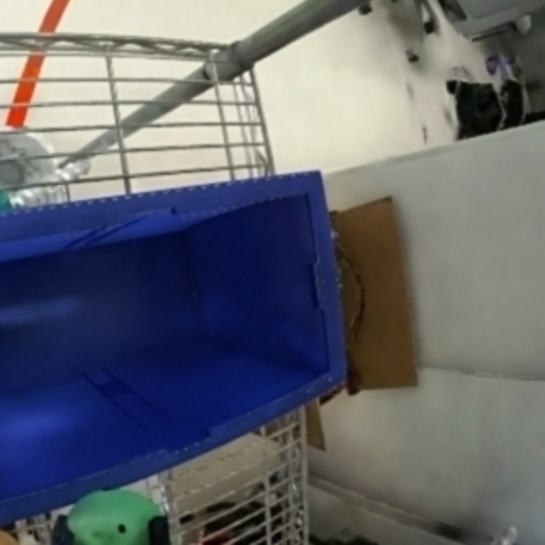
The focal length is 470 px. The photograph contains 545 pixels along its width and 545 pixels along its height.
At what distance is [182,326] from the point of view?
0.373 m

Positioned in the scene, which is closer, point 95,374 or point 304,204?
point 304,204

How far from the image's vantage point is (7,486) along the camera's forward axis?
18.0 cm

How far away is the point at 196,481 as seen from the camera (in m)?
1.248

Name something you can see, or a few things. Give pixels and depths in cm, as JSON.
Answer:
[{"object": "green toy", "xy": [121, 523], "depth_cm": 13.8}]

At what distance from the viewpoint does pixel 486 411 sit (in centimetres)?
95.9

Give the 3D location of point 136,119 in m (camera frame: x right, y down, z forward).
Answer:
(-0.170, -0.196, 0.560)

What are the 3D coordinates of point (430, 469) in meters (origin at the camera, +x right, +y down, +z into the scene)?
(0.420, 0.486, 1.083)

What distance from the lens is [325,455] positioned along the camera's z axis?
135.5 cm

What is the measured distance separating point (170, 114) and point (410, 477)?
114.9cm

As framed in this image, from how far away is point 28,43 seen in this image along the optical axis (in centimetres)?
29.2

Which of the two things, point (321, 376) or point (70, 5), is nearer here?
point (321, 376)

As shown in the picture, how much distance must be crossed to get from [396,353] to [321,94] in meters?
0.966

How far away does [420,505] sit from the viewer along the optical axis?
1112mm

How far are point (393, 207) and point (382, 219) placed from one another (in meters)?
0.036

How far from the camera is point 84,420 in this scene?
25.1cm

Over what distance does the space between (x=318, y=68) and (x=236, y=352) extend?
4.887ft

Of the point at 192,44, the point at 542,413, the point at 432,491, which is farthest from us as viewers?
the point at 432,491
